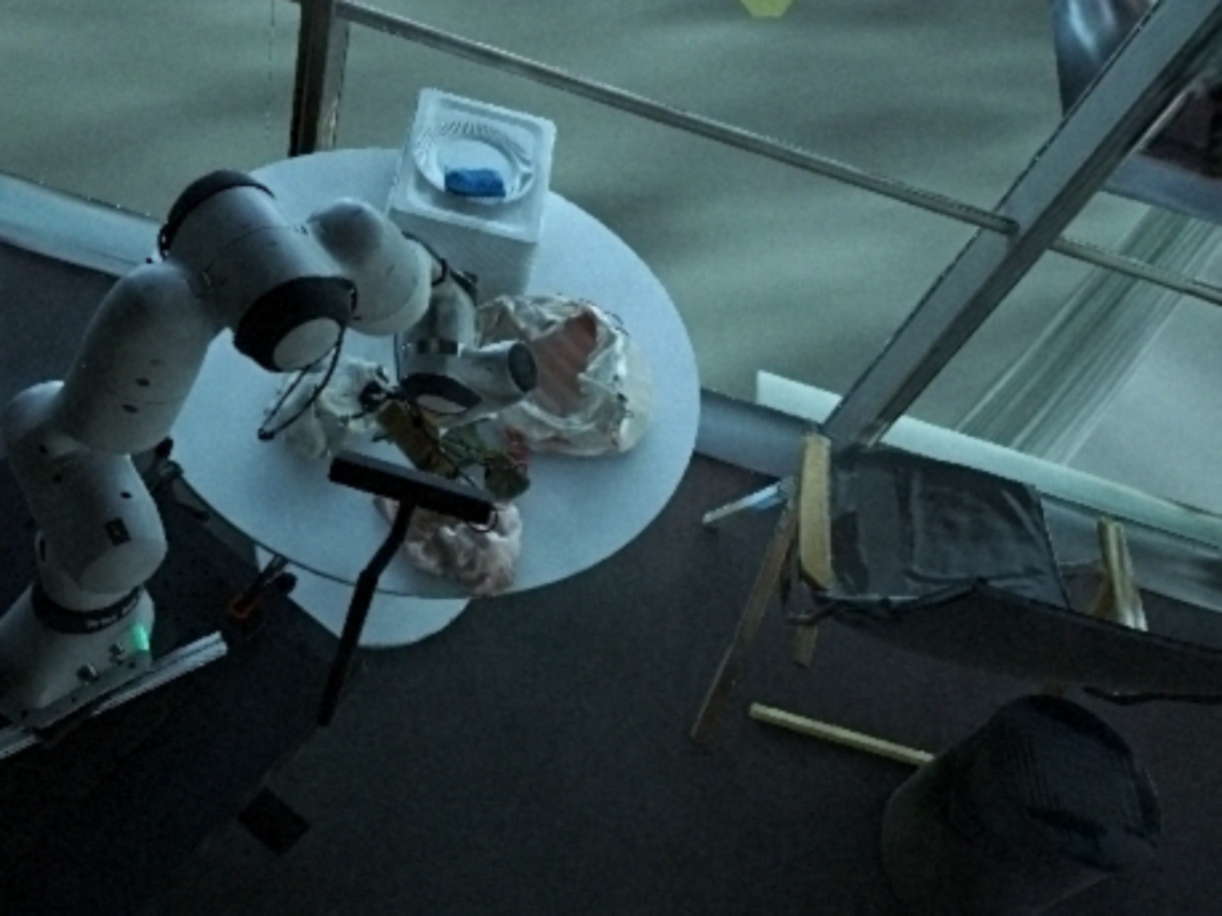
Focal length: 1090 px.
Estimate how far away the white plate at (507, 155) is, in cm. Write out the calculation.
True span ≈ 22.4 cm
Opposite edges: (420, 134), (529, 189)
Span in the image = √((529 - 420)² + (189 - 134)²) = 122 px
Distance = focal length · true span / span in the image = 1090 · 22.4 / 122 = 200.1 cm
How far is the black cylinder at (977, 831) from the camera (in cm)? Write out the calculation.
True span ≈ 57.3 cm
Opposite edges: (889, 876), (1135, 753)
Span in the image = √((1135 - 889)² + (876 - 753)²) = 275 px
Distance = focal length · true span / span in the image = 1090 · 57.3 / 275 = 227.1 cm
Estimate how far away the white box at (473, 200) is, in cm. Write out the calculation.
True span ≈ 27.1 cm
Opposite edges: (394, 179), (543, 219)
Span in the image = √((543 - 394)² + (219 - 179)²) = 154 px
Distance = focal length · true span / span in the image = 1090 · 27.1 / 154 = 191.8 cm
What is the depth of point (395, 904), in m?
2.062
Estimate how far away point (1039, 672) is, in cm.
189.2
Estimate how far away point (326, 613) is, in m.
2.358
